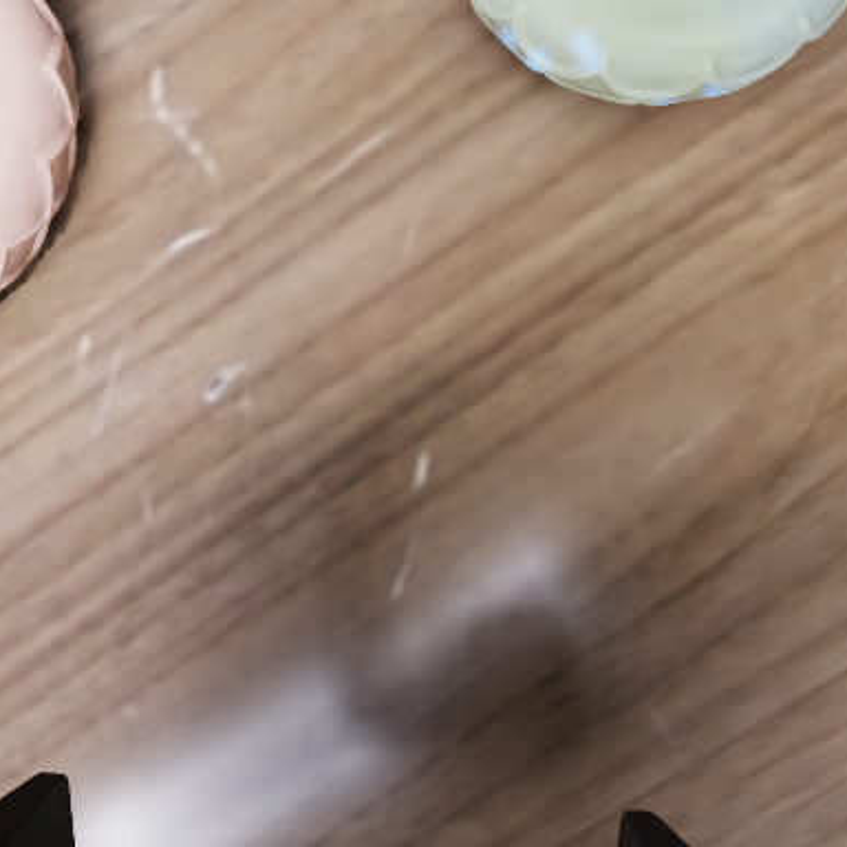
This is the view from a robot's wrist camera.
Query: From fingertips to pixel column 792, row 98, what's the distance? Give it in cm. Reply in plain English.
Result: The gap is 13.3 centimeters.
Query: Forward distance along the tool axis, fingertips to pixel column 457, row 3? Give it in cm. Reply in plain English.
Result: Pixel column 457, row 3 is 10.3 centimeters ahead.
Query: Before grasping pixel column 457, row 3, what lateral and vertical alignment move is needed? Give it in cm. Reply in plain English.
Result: 1.3 centimeters to the right and 7.8 centimeters up, roughly.
